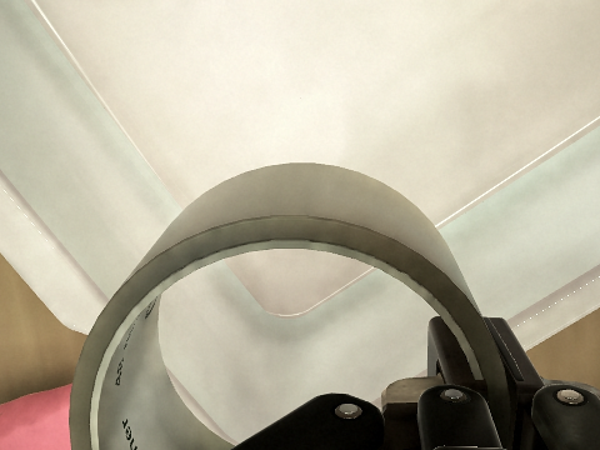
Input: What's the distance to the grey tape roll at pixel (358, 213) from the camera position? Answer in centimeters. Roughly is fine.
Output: 13 centimeters.
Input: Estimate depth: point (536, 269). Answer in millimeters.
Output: 264 millimeters.
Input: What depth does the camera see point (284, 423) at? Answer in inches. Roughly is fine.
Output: 4 inches.
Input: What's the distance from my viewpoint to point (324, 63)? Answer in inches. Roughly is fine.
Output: 13 inches.
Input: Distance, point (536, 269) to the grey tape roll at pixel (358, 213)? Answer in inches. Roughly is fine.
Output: 6 inches.
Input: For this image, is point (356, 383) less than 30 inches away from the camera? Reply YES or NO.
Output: YES.
